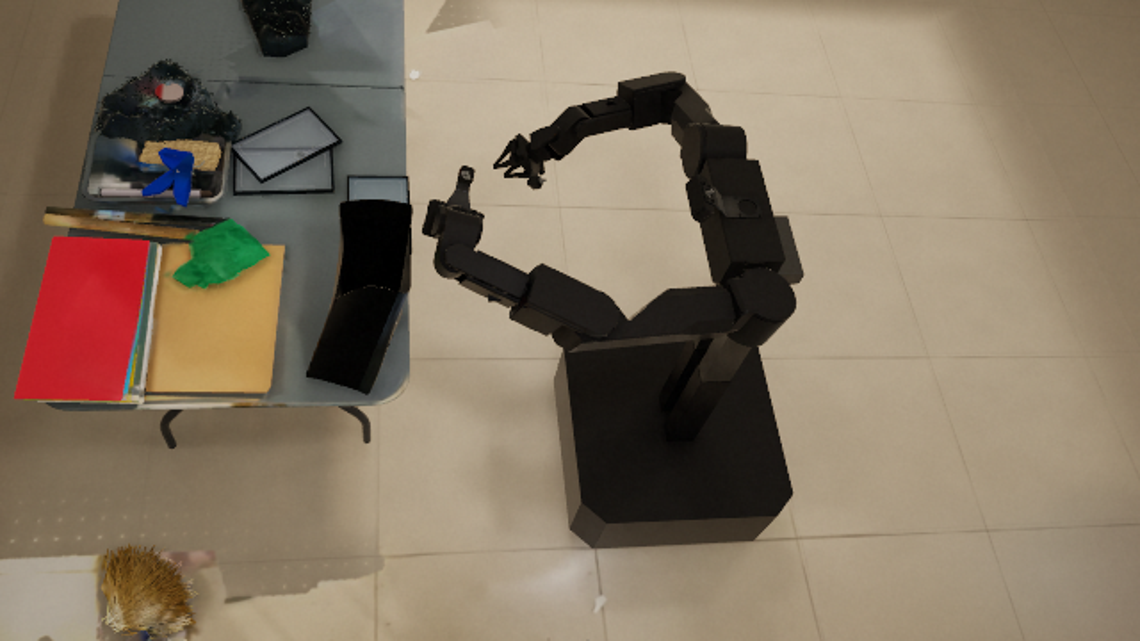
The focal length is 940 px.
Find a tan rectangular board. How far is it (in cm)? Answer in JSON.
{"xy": [203, 328], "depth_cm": 202.5}
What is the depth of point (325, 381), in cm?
202.6
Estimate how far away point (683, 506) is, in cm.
255.0
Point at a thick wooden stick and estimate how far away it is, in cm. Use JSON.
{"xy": [50, 219], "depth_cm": 210.4}
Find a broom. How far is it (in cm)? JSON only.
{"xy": [132, 588], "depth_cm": 237.4}
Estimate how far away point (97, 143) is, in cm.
222.0
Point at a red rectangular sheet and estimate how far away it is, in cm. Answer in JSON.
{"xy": [82, 296], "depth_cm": 199.9}
